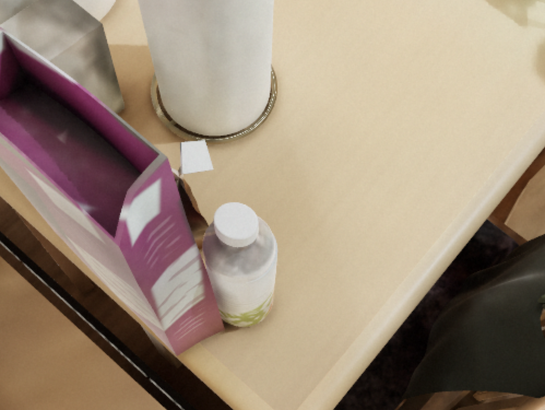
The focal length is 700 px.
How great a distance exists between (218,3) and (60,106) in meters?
0.169

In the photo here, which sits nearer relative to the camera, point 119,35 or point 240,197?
point 240,197

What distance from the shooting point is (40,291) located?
61.84 inches

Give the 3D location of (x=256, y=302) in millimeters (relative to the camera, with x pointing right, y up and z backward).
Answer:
(-16, -94, -674)

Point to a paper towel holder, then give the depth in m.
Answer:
(265, 116), 0.850 m

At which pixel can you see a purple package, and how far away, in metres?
(158, 270), 0.549 metres

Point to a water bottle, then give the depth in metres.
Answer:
(245, 296), 0.651 metres

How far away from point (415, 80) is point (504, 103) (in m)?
0.111

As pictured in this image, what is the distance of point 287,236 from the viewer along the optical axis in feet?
2.595

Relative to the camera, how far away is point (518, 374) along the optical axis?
670mm

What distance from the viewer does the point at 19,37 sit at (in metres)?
0.726

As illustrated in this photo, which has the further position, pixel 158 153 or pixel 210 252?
pixel 210 252

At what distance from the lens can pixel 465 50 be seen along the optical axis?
2.950ft

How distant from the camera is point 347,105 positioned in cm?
86.5

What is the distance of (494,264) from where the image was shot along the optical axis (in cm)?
111.0

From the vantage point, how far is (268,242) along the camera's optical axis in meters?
0.608

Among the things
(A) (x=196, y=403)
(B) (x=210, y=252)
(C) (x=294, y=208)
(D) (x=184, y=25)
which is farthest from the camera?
(A) (x=196, y=403)

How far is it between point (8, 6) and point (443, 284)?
2.410 ft

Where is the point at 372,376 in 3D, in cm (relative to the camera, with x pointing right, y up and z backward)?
(14.9, -25.4, -103.5)

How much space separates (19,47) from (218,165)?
332mm
